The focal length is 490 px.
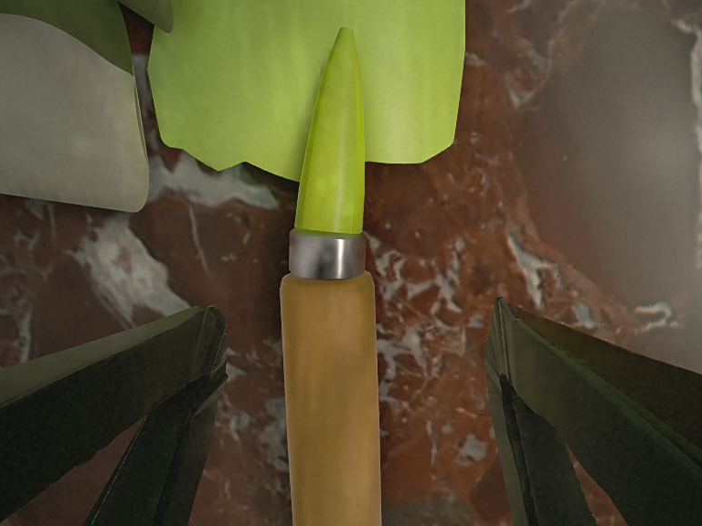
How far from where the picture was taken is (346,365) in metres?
0.106

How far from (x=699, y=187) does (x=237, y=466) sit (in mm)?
143

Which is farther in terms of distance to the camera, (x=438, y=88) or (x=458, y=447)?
(x=458, y=447)

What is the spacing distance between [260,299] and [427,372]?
0.048m

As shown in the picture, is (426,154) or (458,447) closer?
(426,154)

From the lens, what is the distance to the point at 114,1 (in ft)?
0.375

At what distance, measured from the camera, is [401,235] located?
0.411ft

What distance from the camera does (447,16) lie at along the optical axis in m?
0.110

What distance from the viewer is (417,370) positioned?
13.1 centimetres

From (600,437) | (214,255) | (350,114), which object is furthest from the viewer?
(214,255)

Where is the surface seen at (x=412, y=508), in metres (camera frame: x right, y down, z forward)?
(0.018, 0.069, 0.138)

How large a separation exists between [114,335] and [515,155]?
0.096m

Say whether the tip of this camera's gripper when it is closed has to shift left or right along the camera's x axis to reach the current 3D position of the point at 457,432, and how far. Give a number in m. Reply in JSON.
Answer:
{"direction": "right", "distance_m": 0.028}

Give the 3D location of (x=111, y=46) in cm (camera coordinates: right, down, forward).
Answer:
(-5.0, -4.6, 11.0)

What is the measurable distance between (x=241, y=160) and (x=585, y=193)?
8.5 cm

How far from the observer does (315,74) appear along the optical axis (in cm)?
10.7

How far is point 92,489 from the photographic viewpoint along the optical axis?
0.463 feet

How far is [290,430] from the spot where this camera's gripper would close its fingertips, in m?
0.036

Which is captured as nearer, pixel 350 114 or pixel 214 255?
pixel 350 114

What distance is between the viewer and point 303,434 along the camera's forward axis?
11.1 cm

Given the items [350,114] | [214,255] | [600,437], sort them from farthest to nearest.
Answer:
1. [214,255]
2. [350,114]
3. [600,437]

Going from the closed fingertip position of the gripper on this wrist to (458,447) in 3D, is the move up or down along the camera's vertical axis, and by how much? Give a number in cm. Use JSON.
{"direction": "down", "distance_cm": 3.6}

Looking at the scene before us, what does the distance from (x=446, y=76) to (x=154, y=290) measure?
0.294 ft

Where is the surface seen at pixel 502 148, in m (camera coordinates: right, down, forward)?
(0.038, -0.029, 0.120)

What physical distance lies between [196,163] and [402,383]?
0.254 ft

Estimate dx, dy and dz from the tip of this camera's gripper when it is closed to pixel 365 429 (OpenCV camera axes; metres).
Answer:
(0.002, 0.023, 0.020)

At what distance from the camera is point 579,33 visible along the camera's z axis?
11.5cm
